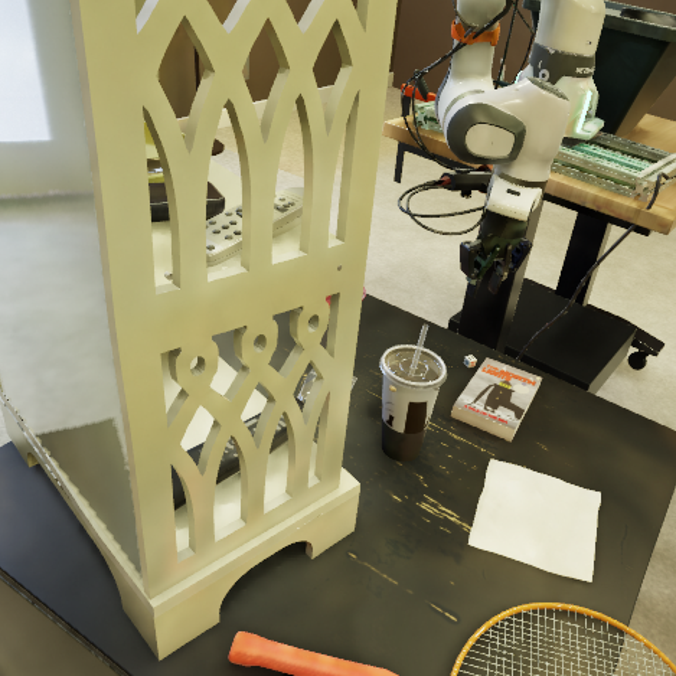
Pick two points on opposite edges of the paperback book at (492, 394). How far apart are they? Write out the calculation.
Real span ~ 10.9 cm
Endpoints: (468, 383), (526, 411)
Span in pixels = sqrt((526 - 468)**2 + (411 - 383)**2) = 64 px
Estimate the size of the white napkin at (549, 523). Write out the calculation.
Real span ~ 16.4 cm
Endpoints: (478, 500), (595, 538)
Span in pixels = sqrt((595 - 478)**2 + (538 - 500)**2) = 123 px
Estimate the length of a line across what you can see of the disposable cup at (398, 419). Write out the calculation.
Real span ~ 6.7 cm
Endpoints: (382, 416), (428, 425)
Span in pixels = sqrt((428 - 382)**2 + (425 - 416)**2) = 47 px
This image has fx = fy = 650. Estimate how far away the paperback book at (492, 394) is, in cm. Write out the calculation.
Depth = focal length * real span / span in pixels = 650 * 10.9 / 64 = 110.7 cm
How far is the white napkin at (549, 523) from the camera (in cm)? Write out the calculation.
Depth = focal length * real span / span in pixels = 650 * 16.4 / 123 = 86.7 cm
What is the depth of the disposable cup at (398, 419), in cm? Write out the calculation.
Depth = focal length * real span / span in pixels = 650 * 6.7 / 47 = 92.7 cm
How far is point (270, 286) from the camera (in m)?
0.538
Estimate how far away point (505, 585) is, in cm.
80.4
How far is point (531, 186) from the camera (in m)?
0.971
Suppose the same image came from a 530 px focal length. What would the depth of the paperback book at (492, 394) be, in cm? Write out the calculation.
Depth = focal length * real span / span in pixels = 530 * 10.9 / 64 = 90.3 cm
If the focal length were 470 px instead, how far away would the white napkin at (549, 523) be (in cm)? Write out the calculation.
Depth = focal length * real span / span in pixels = 470 * 16.4 / 123 = 62.7 cm
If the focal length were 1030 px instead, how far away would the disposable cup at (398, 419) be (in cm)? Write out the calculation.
Depth = focal length * real span / span in pixels = 1030 * 6.7 / 47 = 146.8 cm
